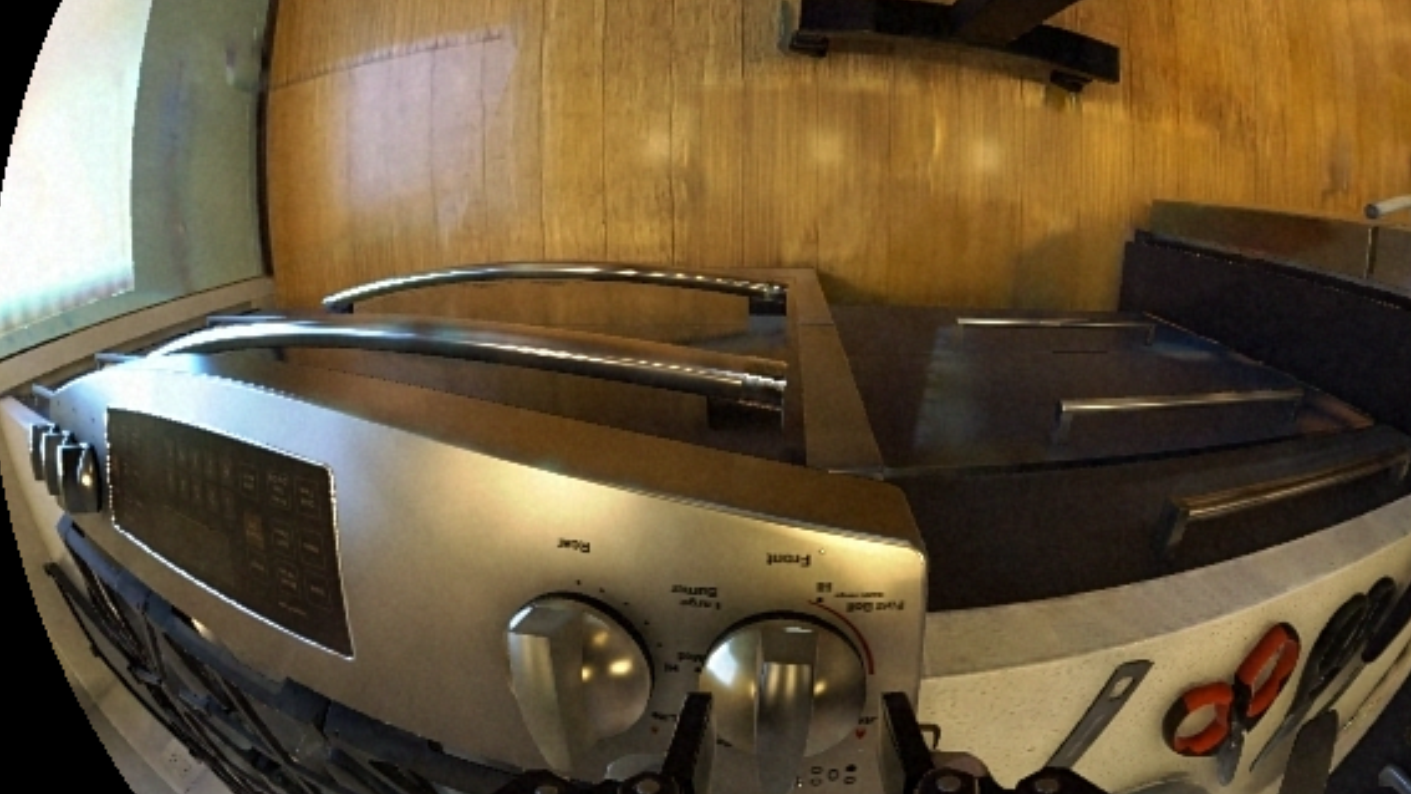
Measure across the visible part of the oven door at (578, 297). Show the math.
True size: about 7.1 cm
Edge pixels: (578, 261), (578, 326)
Size in pixels = 326 - 261 = 65 px
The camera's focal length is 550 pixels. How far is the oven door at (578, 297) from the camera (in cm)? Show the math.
Distance = focal length * true size / size in pixels = 550 * 7.1 / 65 = 60.1 cm
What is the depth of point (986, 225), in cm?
102.2
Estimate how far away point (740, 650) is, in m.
0.145
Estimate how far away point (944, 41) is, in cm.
80.6
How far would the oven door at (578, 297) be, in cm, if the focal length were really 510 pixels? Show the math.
Distance = focal length * true size / size in pixels = 510 * 7.1 / 65 = 55.7 cm
